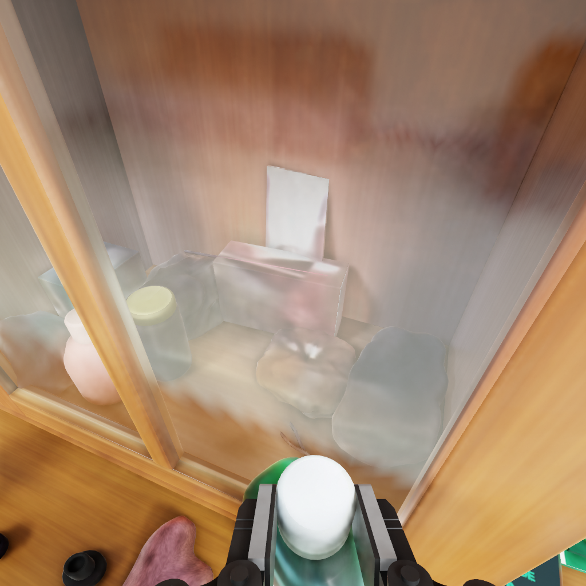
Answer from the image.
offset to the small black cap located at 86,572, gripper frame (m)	0.187 left, 0.173 down and 0.151 forward
